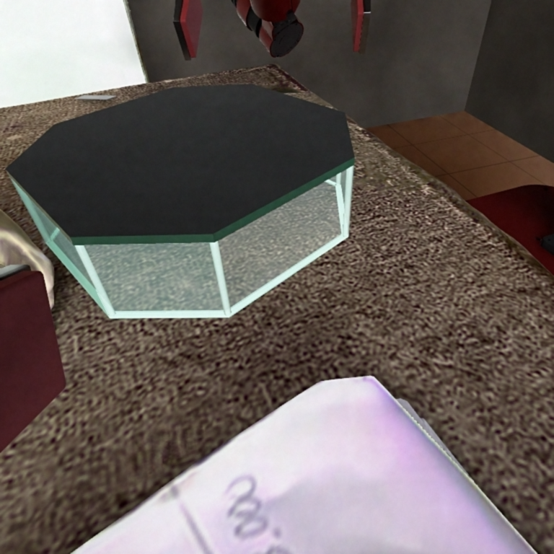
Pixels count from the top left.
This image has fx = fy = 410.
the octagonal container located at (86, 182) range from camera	16.2 cm
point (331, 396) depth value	10.9 cm
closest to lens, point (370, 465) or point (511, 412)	Point (370, 465)
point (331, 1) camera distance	164.0 cm
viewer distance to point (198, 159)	17.1 cm
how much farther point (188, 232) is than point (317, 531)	4.2 cm
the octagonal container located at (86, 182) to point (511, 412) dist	17.0 cm
